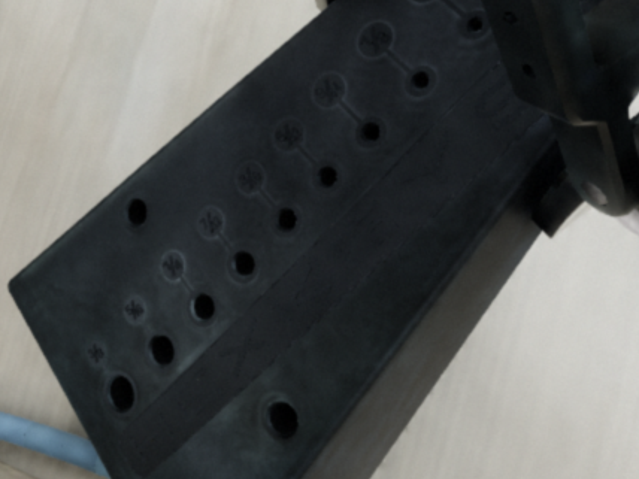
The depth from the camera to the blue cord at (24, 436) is twenty-five centimetres.
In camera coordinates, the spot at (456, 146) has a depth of fourteen centimetres.
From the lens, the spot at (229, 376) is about seventeen centimetres away.
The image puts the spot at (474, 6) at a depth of fourteen centimetres.
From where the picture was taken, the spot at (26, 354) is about twenty-seven centimetres away.
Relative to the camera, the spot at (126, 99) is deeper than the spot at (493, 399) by five centimetres.
